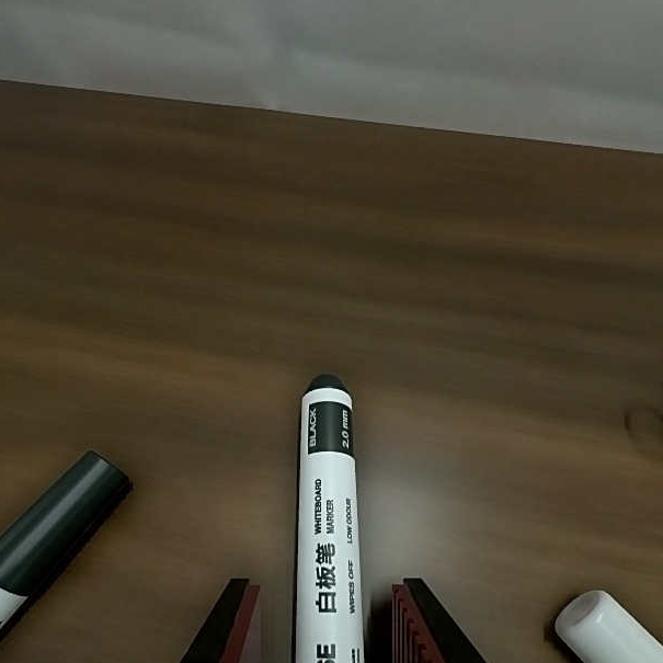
**How far from the spot at <536, 256> is the spot at <321, 594> in centimetres? Leave out the unit.**
17.7

**Kindly provide the distance between the spot at <251, 277> and the spot at <560, 287>. In centimetres, please. Leave out the unit.**
13.7

**the spot at <321, 594> further than 4 centimetres from cam
Yes or no?**
yes

**Give the 3D distance separating the spot at <523, 352> and the spot at <379, 132>. In centimetres, please. Leave out the unit.**
17.6

**How far away from the viewer does the spot at <445, 150> sit in centimetres? Leave out the unit.**
25.8

